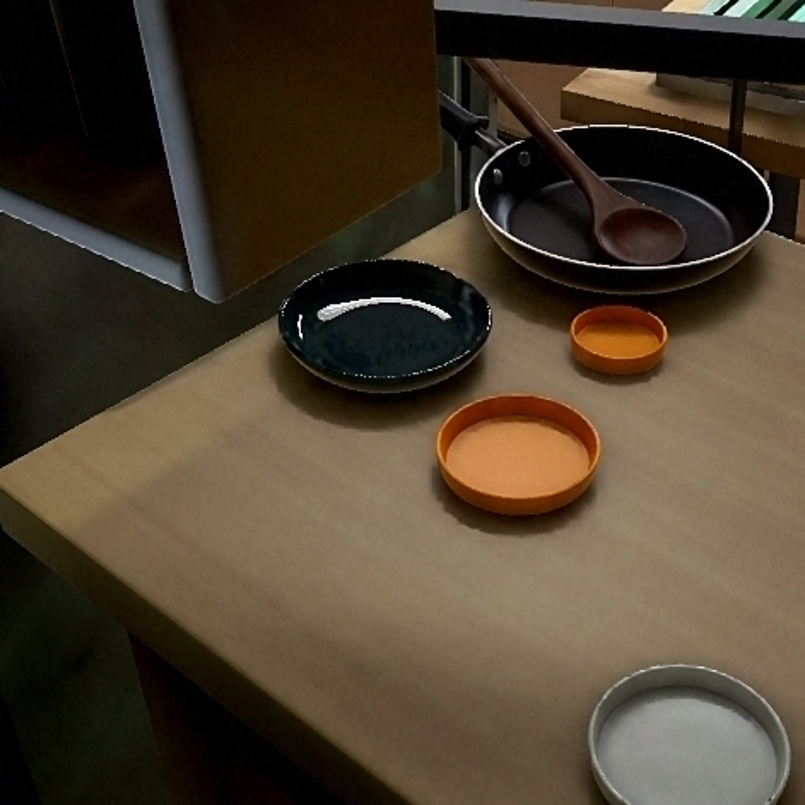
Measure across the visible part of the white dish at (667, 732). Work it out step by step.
Actual span ≈ 8.5 cm
Edges: (587, 742), (789, 742)
Apparent span = 789 - 587 = 202 px
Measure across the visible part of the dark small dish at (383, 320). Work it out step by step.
Actual span ≈ 12.8 cm
Edges: (279, 326), (491, 326)
Apparent span = 491 - 279 = 212 px
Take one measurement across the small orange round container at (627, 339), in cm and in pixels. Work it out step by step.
Actual span ≈ 6.0 cm
Edges: (570, 339), (666, 339)
Apparent span = 666 - 570 = 96 px
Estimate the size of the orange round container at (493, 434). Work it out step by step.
Actual span ≈ 8.7 cm
Edges: (437, 454), (599, 454)
Apparent span = 599 - 437 = 162 px
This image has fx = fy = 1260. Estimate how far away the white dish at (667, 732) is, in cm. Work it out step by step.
Depth = focal length · actual span / apparent span = 1260 · 8.5 / 202 = 53.0 cm
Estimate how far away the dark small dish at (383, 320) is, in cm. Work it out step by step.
Depth = focal length · actual span / apparent span = 1260 · 12.8 / 212 = 76.1 cm
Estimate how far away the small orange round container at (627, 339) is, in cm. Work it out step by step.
Depth = focal length · actual span / apparent span = 1260 · 6.0 / 96 = 78.8 cm
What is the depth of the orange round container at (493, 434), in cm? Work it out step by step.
Depth = focal length · actual span / apparent span = 1260 · 8.7 / 162 = 67.7 cm
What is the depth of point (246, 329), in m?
1.12
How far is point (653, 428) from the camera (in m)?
0.72
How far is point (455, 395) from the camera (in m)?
0.74
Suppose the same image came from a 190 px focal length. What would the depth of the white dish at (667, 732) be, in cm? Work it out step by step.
Depth = focal length · actual span / apparent span = 190 · 8.5 / 202 = 8.0 cm
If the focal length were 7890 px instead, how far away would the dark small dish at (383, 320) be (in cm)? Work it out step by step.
Depth = focal length · actual span / apparent span = 7890 · 12.8 / 212 = 476.4 cm
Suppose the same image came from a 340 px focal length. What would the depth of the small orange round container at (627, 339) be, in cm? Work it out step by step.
Depth = focal length · actual span / apparent span = 340 · 6.0 / 96 = 21.2 cm
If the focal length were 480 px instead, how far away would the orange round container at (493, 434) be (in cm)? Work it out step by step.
Depth = focal length · actual span / apparent span = 480 · 8.7 / 162 = 25.8 cm
